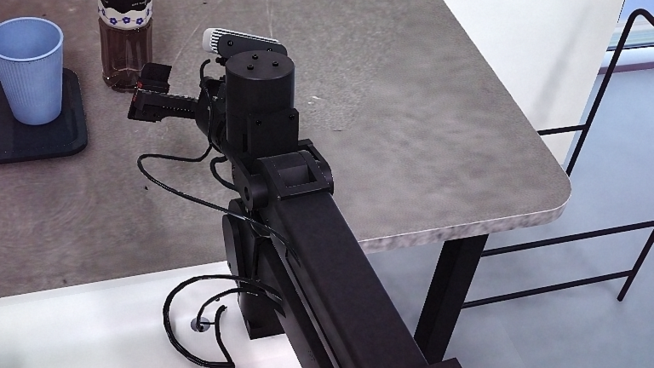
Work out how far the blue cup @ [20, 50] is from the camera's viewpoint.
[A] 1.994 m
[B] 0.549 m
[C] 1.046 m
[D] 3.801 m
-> [C]
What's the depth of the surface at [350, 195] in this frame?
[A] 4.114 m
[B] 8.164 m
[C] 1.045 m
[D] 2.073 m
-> [C]
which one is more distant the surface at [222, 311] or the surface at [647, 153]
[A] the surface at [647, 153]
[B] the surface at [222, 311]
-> [A]
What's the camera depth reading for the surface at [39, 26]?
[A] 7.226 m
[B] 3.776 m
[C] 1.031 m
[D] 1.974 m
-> [C]
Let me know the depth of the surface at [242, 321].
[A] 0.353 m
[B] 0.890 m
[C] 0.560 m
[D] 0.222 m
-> [B]
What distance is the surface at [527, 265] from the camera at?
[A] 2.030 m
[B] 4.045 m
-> [A]
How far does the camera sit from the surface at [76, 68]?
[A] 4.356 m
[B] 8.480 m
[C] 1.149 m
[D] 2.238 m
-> [C]
